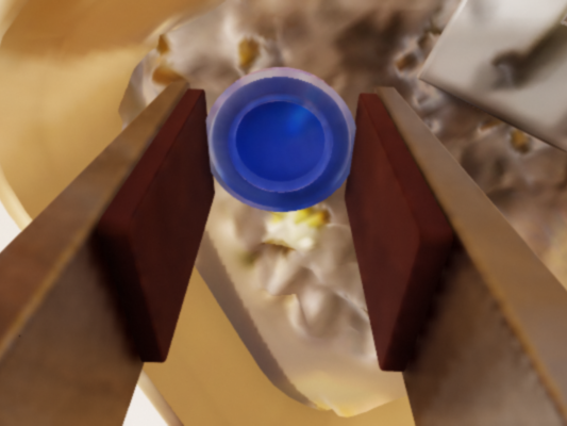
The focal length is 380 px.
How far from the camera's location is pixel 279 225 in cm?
11.7

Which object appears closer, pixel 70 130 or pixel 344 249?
pixel 70 130

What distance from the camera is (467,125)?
111 mm

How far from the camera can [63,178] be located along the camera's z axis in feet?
0.314

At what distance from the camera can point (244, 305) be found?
0.415ft

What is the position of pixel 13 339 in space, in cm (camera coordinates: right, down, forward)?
(-1.8, 0.9, 2.5)

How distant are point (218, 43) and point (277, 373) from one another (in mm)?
108

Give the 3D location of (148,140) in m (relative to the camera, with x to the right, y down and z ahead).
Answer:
(-0.018, -0.010, 0.050)

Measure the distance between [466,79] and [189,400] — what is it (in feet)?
0.370

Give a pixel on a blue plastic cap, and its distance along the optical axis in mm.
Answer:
(259, 125), 74 mm

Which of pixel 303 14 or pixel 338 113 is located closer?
pixel 338 113

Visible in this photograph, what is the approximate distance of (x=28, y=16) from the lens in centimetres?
7.3

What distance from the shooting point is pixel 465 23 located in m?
0.093

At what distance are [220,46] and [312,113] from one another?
1.96 inches

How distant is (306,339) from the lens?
125mm

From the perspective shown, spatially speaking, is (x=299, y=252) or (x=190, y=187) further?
(x=299, y=252)

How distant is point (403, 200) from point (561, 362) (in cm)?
2.1

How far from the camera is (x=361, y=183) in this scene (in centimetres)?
6.5
